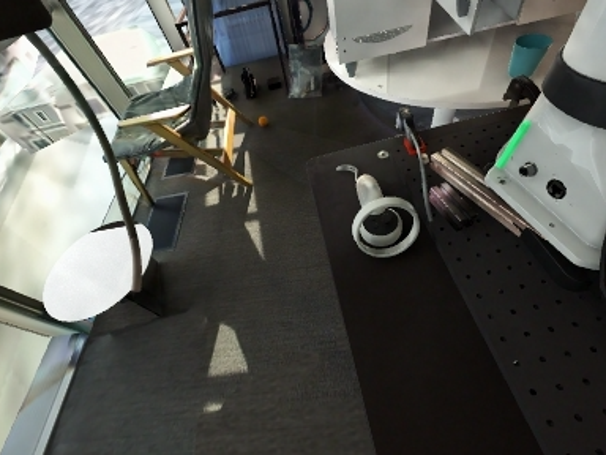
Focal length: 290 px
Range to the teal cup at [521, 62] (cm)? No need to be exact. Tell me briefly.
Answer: About 72 cm.
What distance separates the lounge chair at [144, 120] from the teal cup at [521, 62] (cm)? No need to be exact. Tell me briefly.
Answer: My estimate is 146 cm.
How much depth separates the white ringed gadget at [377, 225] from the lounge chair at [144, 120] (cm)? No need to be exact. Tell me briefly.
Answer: The lounge chair at [144, 120] sits 97 cm further back.
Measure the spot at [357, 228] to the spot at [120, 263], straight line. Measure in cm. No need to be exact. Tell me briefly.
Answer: roughly 113 cm
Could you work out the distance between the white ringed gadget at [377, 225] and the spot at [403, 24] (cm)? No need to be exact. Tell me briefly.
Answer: Best guess: 69 cm.
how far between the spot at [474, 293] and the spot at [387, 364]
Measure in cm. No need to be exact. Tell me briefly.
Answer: 13 cm
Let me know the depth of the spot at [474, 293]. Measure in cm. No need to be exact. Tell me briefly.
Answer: It's 34 cm away.
